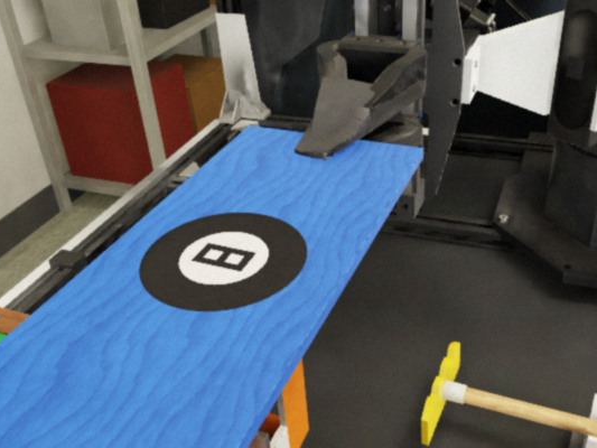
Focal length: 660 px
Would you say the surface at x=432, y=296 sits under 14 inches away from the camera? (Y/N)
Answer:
N
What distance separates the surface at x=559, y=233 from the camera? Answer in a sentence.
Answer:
The surface at x=559, y=233 has a depth from the camera of 20.5 inches.
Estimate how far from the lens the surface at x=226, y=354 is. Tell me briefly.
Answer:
The surface at x=226, y=354 is at a depth of 7.2 inches.
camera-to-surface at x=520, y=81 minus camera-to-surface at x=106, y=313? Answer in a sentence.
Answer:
From the camera, the surface at x=520, y=81 is more distant than the surface at x=106, y=313 by 6.3 inches.
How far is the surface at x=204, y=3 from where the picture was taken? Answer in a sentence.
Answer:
Seen from the camera, the surface at x=204, y=3 lies at a depth of 81.9 inches.
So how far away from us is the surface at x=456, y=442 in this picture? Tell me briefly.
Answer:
The surface at x=456, y=442 sits 15.3 inches from the camera.
